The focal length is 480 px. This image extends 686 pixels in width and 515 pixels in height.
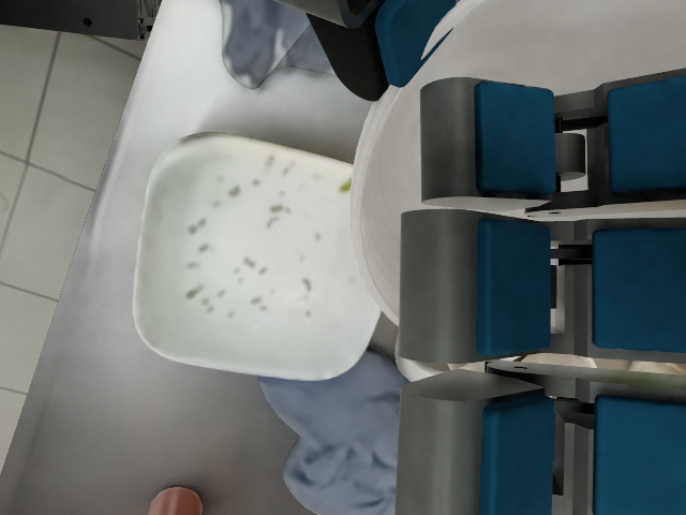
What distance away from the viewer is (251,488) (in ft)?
1.387

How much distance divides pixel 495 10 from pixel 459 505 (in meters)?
0.114

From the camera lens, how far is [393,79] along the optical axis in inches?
3.82

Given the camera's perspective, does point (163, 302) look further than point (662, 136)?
Yes

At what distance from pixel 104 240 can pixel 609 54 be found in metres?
0.294

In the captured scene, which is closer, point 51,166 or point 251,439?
point 251,439

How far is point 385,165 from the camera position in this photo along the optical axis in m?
0.148

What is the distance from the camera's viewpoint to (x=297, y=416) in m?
0.361

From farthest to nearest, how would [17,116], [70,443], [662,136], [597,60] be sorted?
[17,116] → [70,443] → [597,60] → [662,136]

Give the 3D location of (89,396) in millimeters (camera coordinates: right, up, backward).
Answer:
(-189, -103, -363)

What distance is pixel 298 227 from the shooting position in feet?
1.057

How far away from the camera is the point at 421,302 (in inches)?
3.01

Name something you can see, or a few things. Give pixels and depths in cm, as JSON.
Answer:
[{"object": "white dish", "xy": [210, 209], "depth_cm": 30.8}]

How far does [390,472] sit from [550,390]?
0.331 meters

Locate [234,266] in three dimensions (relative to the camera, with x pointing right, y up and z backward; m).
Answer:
(-0.074, -0.006, -0.328)

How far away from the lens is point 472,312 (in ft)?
0.250

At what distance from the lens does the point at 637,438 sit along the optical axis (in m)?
0.083

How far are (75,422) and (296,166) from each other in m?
0.264
